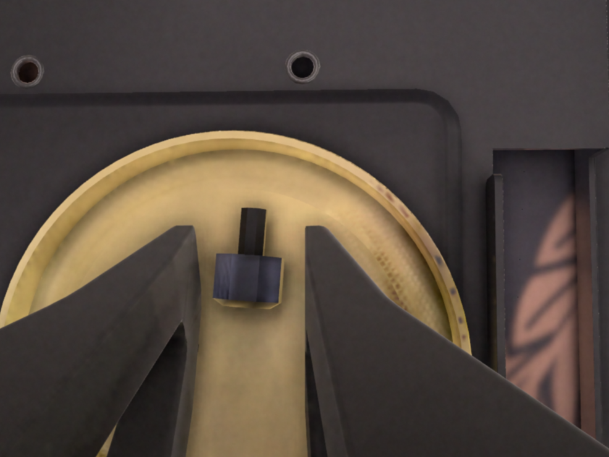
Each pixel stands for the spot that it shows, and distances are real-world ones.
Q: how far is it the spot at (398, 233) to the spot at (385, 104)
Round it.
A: 0.02 meters
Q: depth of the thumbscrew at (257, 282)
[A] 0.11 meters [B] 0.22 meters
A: A
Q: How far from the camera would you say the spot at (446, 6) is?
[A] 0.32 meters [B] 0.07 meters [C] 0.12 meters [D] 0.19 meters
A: C
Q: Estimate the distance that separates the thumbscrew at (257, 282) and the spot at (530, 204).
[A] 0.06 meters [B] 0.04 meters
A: A
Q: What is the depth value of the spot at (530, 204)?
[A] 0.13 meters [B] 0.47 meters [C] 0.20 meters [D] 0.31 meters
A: A
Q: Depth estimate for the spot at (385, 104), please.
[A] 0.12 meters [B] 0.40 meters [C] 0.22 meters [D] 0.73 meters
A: A
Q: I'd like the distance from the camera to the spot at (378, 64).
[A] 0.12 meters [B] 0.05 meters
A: A
